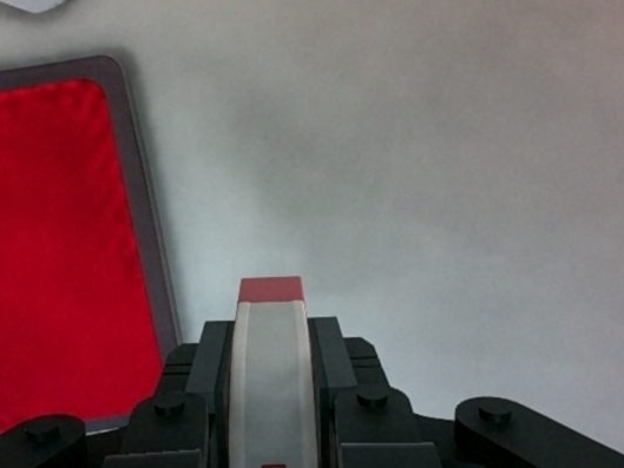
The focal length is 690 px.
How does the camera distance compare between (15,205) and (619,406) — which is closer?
(15,205)

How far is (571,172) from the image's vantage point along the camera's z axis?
0.763 feet

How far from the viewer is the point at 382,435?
102mm

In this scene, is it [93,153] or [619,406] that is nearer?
[93,153]

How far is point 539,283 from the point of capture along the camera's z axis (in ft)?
0.792

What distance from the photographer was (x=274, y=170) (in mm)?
228

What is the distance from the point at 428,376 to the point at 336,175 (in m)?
0.080

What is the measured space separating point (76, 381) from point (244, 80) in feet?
0.376

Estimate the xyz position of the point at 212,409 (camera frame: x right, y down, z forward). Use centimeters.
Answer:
(-1.7, 3.0, 11.9)

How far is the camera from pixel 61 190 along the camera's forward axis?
0.702 ft

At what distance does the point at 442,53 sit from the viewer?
222mm

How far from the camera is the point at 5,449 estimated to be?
9.9 cm

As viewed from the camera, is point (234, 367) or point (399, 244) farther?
point (399, 244)

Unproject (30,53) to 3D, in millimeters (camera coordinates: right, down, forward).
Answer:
(-91, -58, 216)

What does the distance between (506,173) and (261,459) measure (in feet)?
0.479

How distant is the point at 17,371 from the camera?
228 mm

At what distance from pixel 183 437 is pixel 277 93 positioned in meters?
0.143
